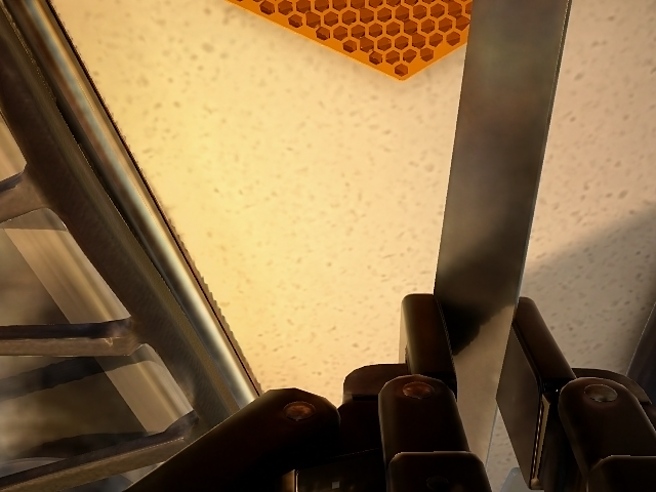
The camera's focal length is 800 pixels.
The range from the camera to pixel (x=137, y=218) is 301 mm.
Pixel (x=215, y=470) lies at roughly 105 mm from the camera.
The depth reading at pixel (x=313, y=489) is 116 mm.
